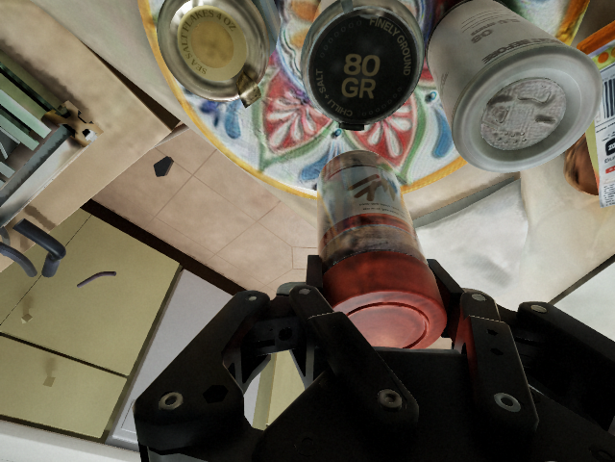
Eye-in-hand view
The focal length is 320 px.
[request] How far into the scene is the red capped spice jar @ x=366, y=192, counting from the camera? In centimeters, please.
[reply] around 16.8 cm
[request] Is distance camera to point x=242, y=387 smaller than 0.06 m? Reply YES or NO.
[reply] NO
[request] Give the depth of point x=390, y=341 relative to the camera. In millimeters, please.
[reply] around 142 mm
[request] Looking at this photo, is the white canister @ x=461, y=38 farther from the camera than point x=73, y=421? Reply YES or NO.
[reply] NO
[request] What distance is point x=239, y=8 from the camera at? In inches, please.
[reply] around 5.3 in
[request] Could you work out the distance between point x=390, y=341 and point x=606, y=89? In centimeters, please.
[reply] around 19.9 cm
